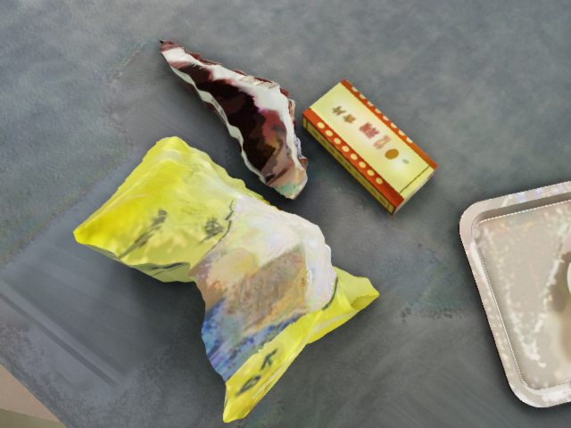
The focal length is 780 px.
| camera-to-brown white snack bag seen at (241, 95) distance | 67.5 centimetres. |
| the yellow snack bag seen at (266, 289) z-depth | 58.6 centimetres. |
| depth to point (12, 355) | 65.0 centimetres. |
